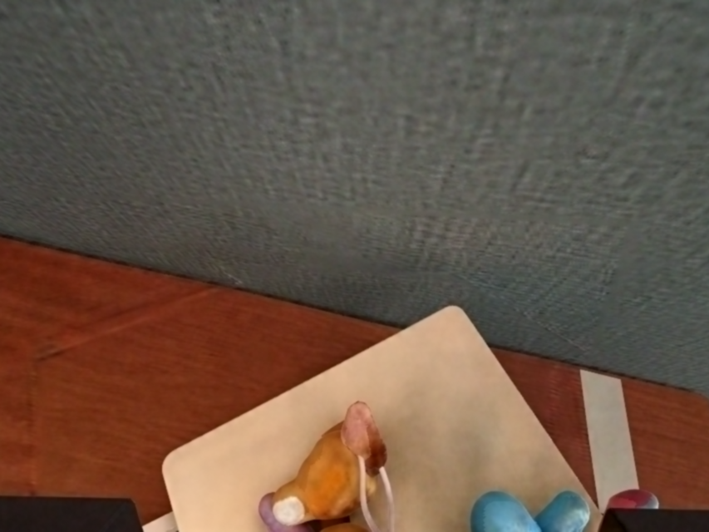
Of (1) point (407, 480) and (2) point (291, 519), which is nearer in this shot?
(2) point (291, 519)

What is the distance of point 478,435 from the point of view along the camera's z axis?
17.1 cm

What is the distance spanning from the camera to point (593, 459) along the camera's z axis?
0.259m

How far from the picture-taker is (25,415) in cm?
26.4

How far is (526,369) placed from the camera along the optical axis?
286 millimetres

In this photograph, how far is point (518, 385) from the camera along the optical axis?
0.920 feet

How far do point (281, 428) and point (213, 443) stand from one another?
0.028 meters

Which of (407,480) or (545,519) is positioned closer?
(545,519)

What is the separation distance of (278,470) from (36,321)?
0.777ft

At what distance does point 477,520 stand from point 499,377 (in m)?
0.071

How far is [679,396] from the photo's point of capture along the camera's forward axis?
28.0 centimetres

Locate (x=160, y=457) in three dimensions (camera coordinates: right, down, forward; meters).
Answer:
(-0.121, 0.120, 0.255)

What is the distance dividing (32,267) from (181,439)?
179mm

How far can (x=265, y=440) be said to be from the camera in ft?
0.550

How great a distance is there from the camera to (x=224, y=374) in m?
0.279

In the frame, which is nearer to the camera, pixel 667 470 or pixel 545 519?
pixel 545 519

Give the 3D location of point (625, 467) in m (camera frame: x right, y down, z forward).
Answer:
(0.183, 0.137, 0.257)
